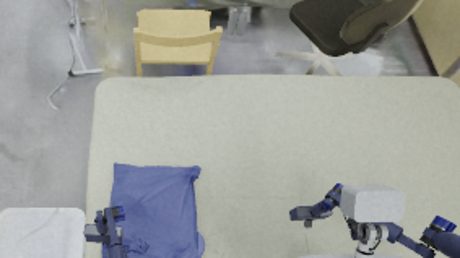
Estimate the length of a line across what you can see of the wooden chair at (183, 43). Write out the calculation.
Physical size ≈ 45.6 cm
Edge pixels: (134, 43), (219, 43)
Apparent size = 219 - 134 = 85 px
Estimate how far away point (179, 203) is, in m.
1.959
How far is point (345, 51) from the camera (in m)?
2.559
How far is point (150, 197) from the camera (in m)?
1.970
